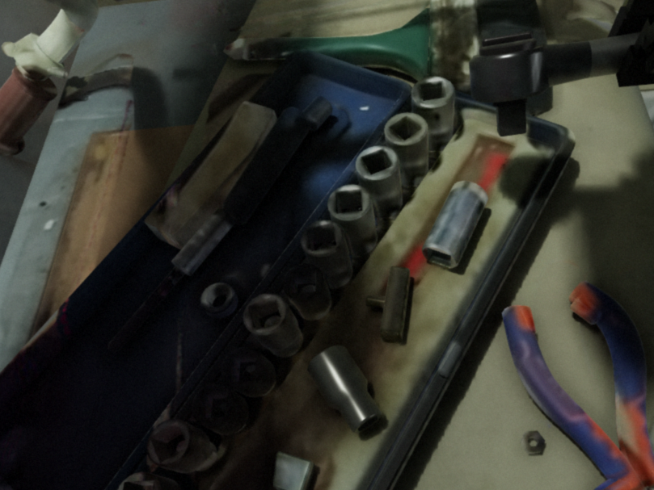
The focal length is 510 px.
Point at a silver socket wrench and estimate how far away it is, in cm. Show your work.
Pixel: (493, 78)
Opposite edges: (471, 91), (620, 66)
Span in the image = √((620 − 471)² + (91 − 66)²) = 151 px
True span ≈ 6.4 cm
Depth = focal length × true span ÷ span in the image = 510 × 6.4 ÷ 151 = 21.6 cm
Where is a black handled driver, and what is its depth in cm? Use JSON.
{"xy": [194, 252], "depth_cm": 29.2}
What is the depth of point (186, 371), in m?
0.28
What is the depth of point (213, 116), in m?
0.37
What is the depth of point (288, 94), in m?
0.37
